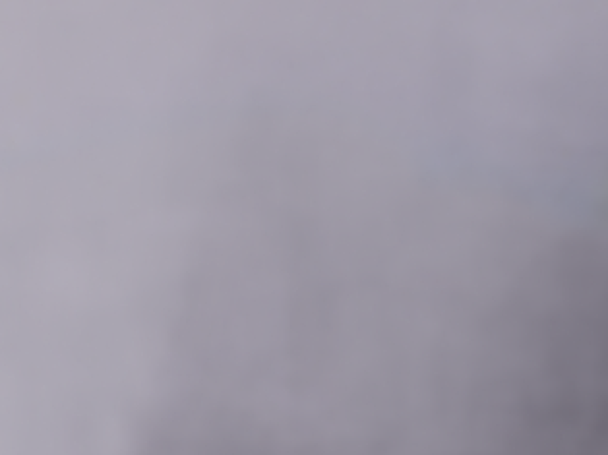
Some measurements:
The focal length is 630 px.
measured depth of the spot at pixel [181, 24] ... 98 mm
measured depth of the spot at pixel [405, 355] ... 89 mm
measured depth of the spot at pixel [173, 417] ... 108 mm
